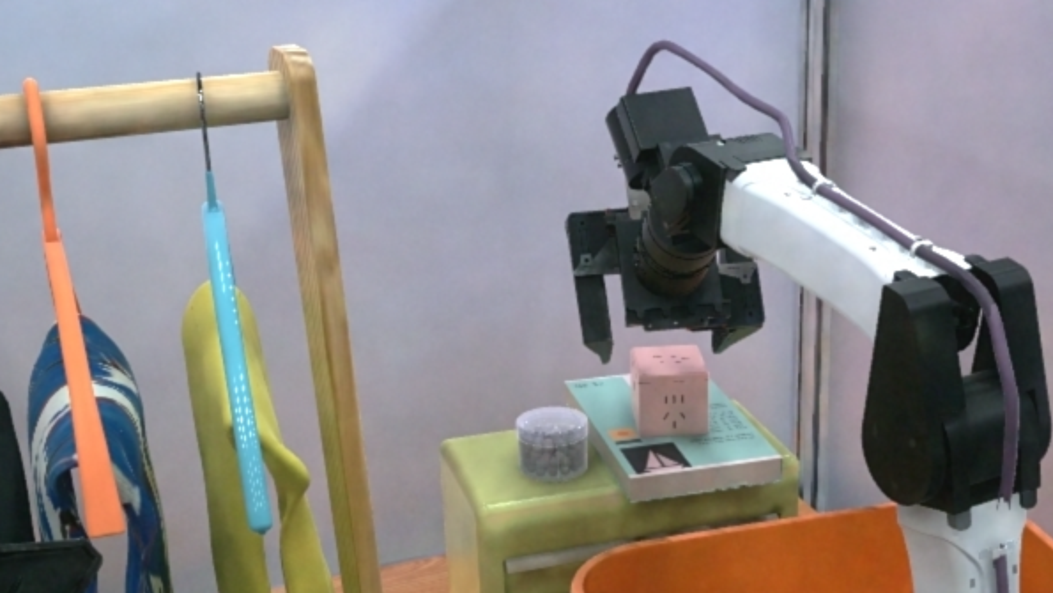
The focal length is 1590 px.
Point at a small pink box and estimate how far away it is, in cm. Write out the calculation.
Pixel: (671, 408)
Opposite edges: (632, 391), (709, 391)
Span in the image = 709 - 632 = 77 px
Actual span ≈ 6.7 cm
Depth = focal length * actual span / span in the image = 1590 * 6.7 / 77 = 138.4 cm
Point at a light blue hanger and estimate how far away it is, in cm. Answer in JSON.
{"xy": [234, 361], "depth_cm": 81.7}
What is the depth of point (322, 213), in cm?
95.5
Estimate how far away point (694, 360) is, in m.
1.351
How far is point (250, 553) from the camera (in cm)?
89.1
